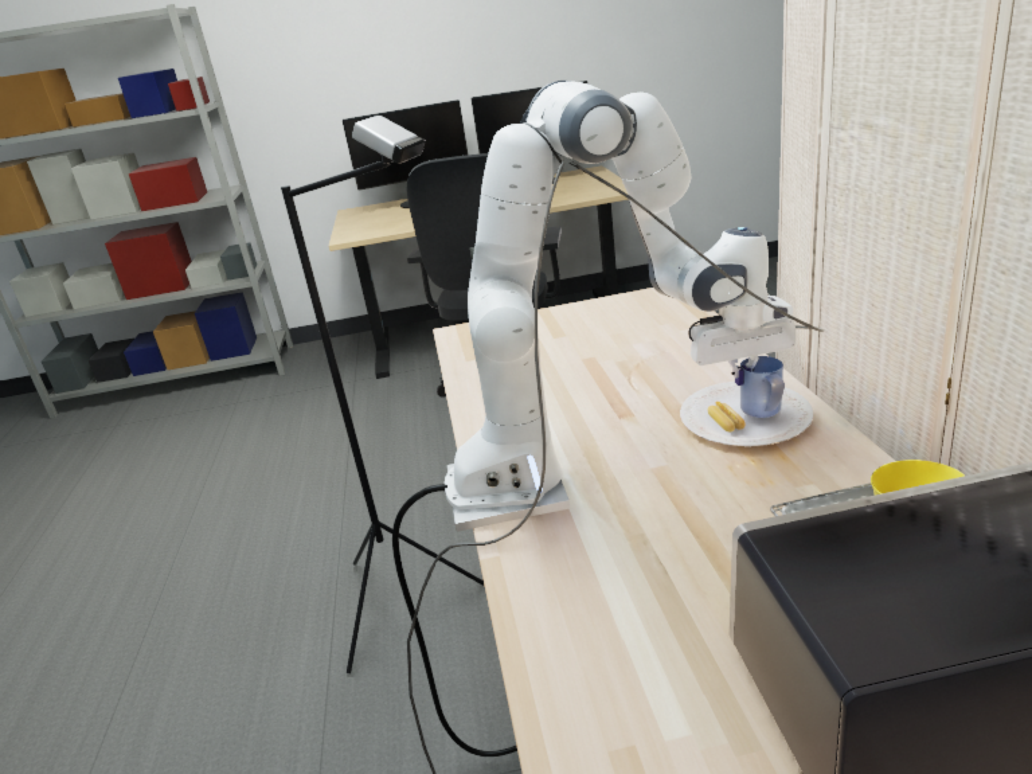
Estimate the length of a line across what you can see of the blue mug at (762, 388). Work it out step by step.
Physical span: about 12.7 cm
Opposite edges: (762, 356), (762, 417)
Span in the image = 417 - 356 = 61 px
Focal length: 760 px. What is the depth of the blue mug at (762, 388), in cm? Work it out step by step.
Depth = focal length * physical span / span in the image = 760 * 12.7 / 61 = 158.2 cm
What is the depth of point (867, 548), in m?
0.842
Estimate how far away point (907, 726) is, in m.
0.706
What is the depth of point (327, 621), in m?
2.320
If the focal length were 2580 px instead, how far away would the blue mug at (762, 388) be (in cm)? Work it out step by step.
Depth = focal length * physical span / span in the image = 2580 * 12.7 / 61 = 537.1 cm
